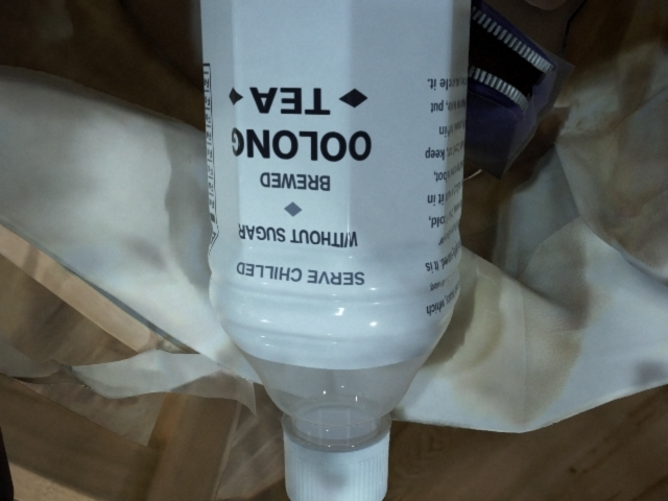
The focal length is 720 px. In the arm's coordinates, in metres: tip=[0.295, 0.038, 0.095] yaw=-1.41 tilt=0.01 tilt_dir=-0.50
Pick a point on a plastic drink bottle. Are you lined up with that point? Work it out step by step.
Plastic drink bottle: pixel (370, 211)
Where the gripper would land: (356, 192)
Error right in the picture ~ 0.002 m
Error up in the picture ~ -0.004 m
Picture right, in the arm's axes = (cos(yaw), sin(yaw)) = (cos(-1.41), sin(-1.41)) = (0.160, -0.987)
Picture up, in the arm's axes = (-sin(yaw), cos(yaw)) = (0.987, 0.160)
Move = error right * picture right + error up * picture up = 0.002 * (0.160, -0.987) + (-0.004) * (0.987, 0.160) = (-0.004, -0.003) m
Goal = tip + move = (0.295, 0.038) + (-0.004, -0.003) = (0.291, 0.035) m
Distance to move = sqrt((-0.004)**2 + (-0.003)**2) = 0.005 m
Lined up (within 0.02 m)? 0.005 < 0.02, so yes
